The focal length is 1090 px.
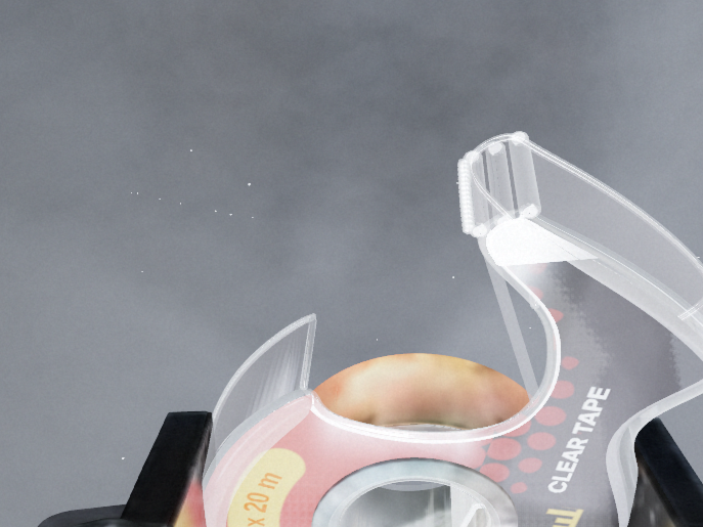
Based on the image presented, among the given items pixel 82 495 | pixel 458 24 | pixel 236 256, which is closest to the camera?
pixel 458 24

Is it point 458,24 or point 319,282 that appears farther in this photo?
point 319,282

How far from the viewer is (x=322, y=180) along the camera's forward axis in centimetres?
19.5

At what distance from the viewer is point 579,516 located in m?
0.161

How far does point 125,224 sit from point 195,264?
1.5 centimetres

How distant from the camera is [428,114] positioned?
0.188 metres

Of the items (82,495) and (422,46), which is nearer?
(422,46)

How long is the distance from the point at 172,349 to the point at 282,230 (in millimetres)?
36

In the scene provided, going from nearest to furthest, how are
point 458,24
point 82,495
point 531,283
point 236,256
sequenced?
point 531,283 → point 458,24 → point 236,256 → point 82,495

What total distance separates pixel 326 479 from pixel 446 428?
1.9 centimetres

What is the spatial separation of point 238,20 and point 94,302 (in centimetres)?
6.5

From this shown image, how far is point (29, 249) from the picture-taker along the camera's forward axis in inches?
7.93

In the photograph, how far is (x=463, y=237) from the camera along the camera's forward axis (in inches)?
8.06

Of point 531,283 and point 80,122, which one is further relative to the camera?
point 80,122

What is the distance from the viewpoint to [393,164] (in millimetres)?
194

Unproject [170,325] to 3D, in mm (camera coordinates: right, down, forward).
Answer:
(-35, 12, 214)

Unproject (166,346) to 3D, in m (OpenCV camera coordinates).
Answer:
(-0.037, 0.016, 0.217)

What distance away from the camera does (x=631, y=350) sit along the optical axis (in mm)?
138

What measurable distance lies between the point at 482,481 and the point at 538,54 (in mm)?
73

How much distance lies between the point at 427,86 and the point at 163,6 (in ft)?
0.150

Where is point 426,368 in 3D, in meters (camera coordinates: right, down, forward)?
(0.011, 0.015, 0.157)

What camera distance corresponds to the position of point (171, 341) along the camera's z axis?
217 millimetres

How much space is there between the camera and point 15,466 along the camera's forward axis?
0.774 feet
